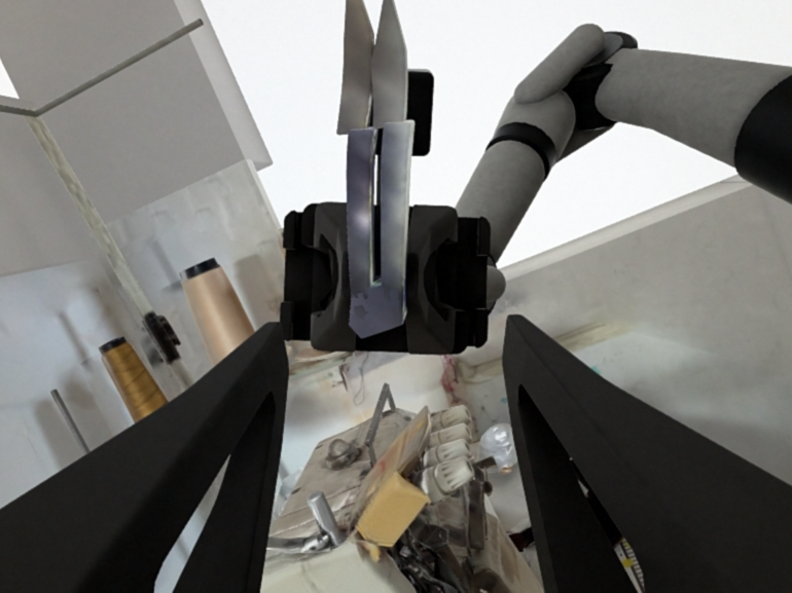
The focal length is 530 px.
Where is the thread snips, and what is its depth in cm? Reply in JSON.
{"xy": [383, 71], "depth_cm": 14.6}
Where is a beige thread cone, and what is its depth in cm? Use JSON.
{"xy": [204, 287], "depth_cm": 69.3}
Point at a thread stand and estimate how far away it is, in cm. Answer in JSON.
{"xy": [164, 341], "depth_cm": 74.2}
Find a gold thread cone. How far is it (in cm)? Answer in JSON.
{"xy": [118, 365], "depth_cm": 64.5}
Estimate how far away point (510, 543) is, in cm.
44.8
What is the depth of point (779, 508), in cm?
5.1
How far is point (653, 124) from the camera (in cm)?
47.0
